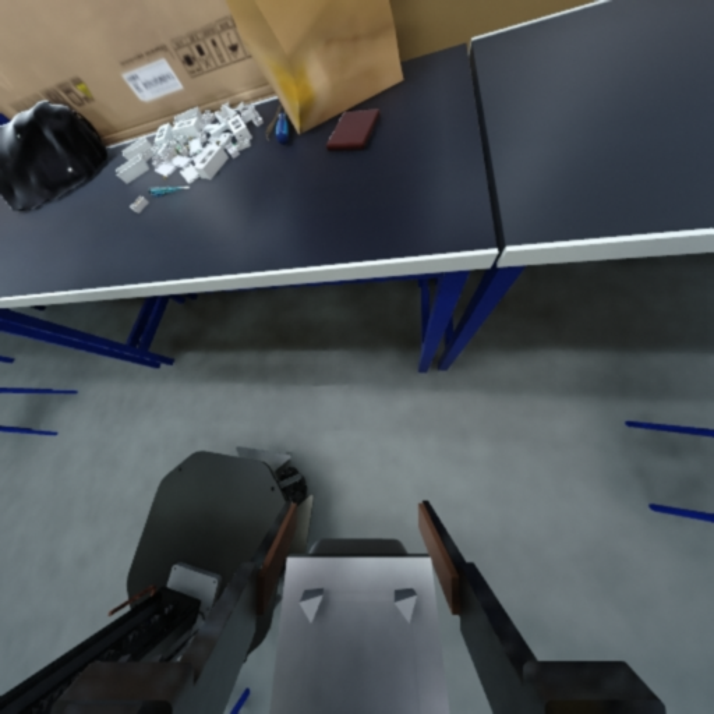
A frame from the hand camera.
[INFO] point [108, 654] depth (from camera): 0.44 metres.
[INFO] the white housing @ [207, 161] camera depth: 0.50 metres.
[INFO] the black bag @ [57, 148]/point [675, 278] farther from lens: Point [675, 278].
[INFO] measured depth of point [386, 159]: 0.40 metres.
